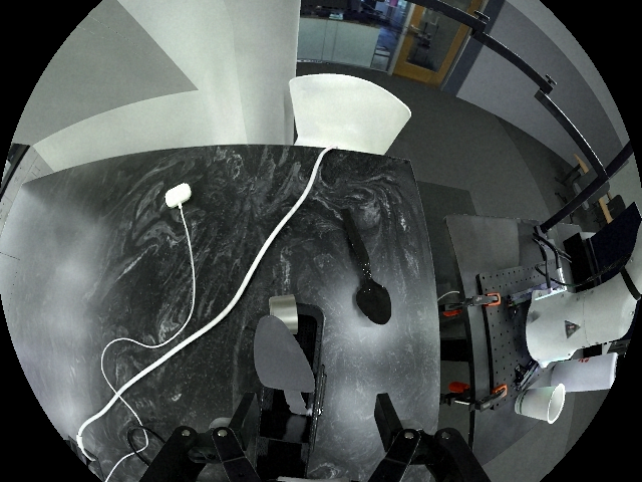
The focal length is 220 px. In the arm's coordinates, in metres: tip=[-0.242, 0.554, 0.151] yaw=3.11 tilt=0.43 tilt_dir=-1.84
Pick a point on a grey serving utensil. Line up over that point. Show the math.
Grey serving utensil: at (288, 364)
Where the gripper would land: (311, 381)
Offset right in the picture ≈ -0.022 m
Offset up in the picture ≈ 0.020 m
Picture right, in the arm's axes = (cos(yaw), sin(yaw)) = (cos(3.11), sin(3.11)) = (-1.000, 0.032)
Picture up, in the arm's axes = (-sin(yaw), cos(yaw)) = (-0.032, -1.000)
Move = offset right × picture right + offset up × picture up = -0.022 × (-1.000, 0.032) + 0.020 × (-0.032, -1.000) = (0.021, -0.021) m
Goal = tip + move = (-0.242, 0.554) + (0.021, -0.021) = (-0.221, 0.533) m
Distance to move = √(0.021² + (-0.021)²) = 0.030 m
Lined up to begin with (within 0.02 m)? 0.030 ≥ 0.02, so no
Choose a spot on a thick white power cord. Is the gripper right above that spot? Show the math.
Thick white power cord: at (314, 170)
Where the gripper would land: (311, 381)
Offset right in the picture ≈ 0.009 m
Offset up in the picture ≈ 0.353 m
Picture right, in the arm's axes = (cos(yaw), sin(yaw)) = (cos(3.11), sin(3.11)) = (-1.000, 0.032)
Picture up, in the arm's axes = (-sin(yaw), cos(yaw)) = (-0.032, -1.000)
Move = offset right × picture right + offset up × picture up = 0.009 × (-1.000, 0.032) + 0.353 × (-0.032, -1.000) = (-0.020, -0.353) m
Goal = tip + move = (-0.242, 0.554) + (-0.020, -0.353) = (-0.262, 0.201) m
Distance to move = √((-0.020)² + (-0.353)²) = 0.354 m
Lined up (within 0.02 m)? 0.354 ≥ 0.02, so no
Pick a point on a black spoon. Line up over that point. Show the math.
Black spoon: at (376, 311)
Where the gripper would land: (311, 381)
Offset right in the picture ≈ 0.114 m
Offset up in the picture ≈ 0.081 m
Picture right, in the arm's axes = (cos(yaw), sin(yaw)) = (cos(3.11), sin(3.11)) = (-1.000, 0.032)
Picture up, in the arm's axes = (-sin(yaw), cos(yaw)) = (-0.032, -1.000)
Move = offset right × picture right + offset up × picture up = 0.114 × (-1.000, 0.032) + 0.081 × (-0.032, -1.000) = (-0.117, -0.077) m
Goal = tip + move = (-0.242, 0.554) + (-0.117, -0.077) = (-0.359, 0.477) m
Distance to move = √((-0.117)² + (-0.077)²) = 0.140 m
Lined up to begin with (within 0.02 m)? 0.140 ≥ 0.02, so no
